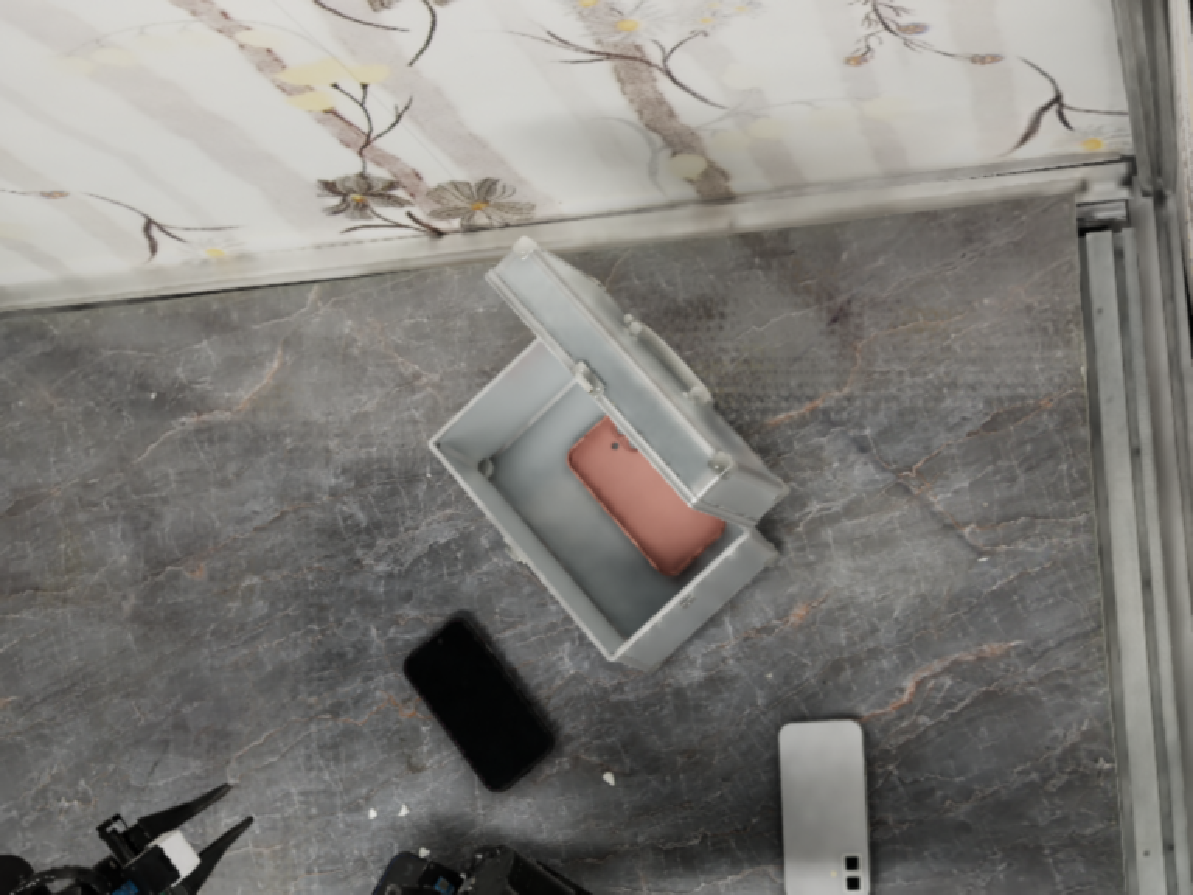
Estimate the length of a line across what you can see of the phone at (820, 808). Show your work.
Physical span ≈ 7.2 cm
Endpoints: (781, 810), (867, 806)
Span in the image = √((867 - 781)² + (810 - 806)²) = 86 px
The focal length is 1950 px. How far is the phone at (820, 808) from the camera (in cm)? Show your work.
Depth = focal length × physical span / span in the image = 1950 × 7.2 / 86 = 163.3 cm
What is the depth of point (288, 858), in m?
1.747
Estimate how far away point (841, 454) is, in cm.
167.1
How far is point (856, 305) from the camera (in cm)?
169.4
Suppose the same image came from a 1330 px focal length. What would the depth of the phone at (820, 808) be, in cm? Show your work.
Depth = focal length × physical span / span in the image = 1330 × 7.2 / 86 = 111.3 cm
